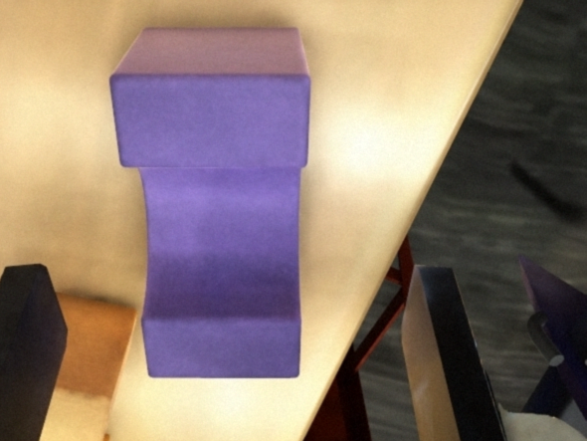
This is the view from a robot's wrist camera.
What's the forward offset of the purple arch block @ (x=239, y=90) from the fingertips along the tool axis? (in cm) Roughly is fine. 2 cm
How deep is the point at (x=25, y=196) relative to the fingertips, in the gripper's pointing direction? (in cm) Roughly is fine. 5 cm
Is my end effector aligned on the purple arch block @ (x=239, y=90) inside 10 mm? no
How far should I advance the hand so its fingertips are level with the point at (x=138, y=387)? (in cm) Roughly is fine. 4 cm
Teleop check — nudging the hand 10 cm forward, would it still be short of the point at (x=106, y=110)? no
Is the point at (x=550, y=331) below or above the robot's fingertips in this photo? below
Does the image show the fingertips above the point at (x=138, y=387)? yes
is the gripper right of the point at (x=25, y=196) yes
